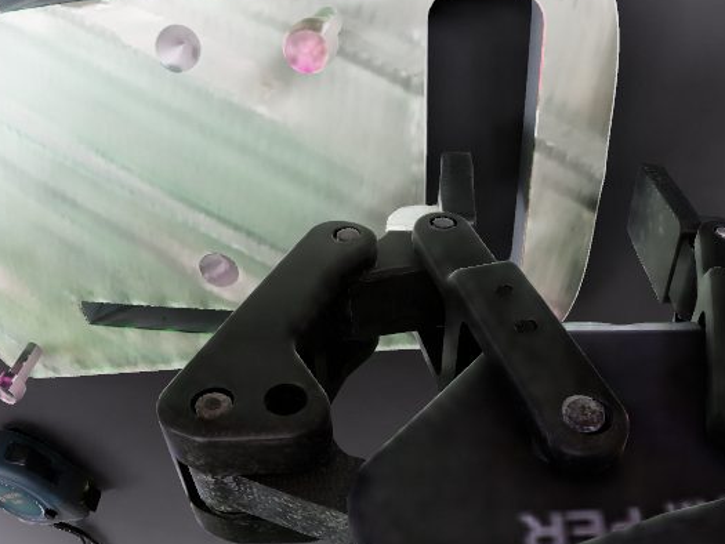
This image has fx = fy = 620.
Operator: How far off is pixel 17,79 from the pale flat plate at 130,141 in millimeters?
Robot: 41 millimeters
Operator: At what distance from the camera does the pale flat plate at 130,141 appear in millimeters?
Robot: 164 millimeters
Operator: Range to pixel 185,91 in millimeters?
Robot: 154 millimeters
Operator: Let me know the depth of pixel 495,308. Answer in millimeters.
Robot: 90 millimeters
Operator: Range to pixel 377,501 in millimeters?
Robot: 70 millimeters
